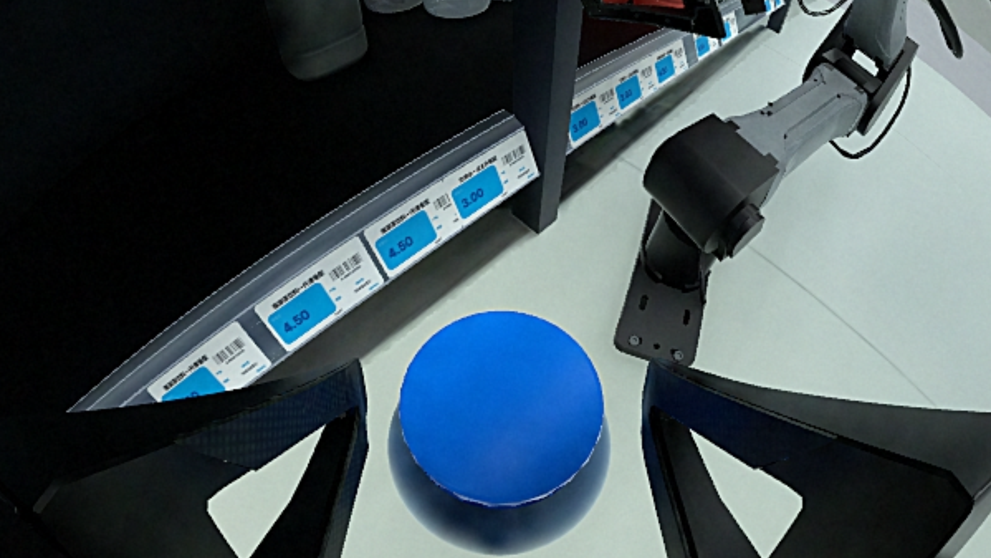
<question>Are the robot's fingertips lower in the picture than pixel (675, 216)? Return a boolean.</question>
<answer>true</answer>
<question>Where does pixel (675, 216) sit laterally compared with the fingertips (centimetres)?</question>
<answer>right: 12.0 cm</answer>
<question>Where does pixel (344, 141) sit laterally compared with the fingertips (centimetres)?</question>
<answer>left: 12.7 cm</answer>
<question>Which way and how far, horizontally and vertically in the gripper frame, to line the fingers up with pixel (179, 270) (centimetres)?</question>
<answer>left: 23.4 cm and down: 3.1 cm</answer>
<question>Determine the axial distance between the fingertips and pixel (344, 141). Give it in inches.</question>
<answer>about 9.9 in</answer>
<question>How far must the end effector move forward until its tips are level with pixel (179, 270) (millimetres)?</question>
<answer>about 148 mm</answer>
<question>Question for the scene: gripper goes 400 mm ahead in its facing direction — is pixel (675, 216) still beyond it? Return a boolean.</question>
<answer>false</answer>
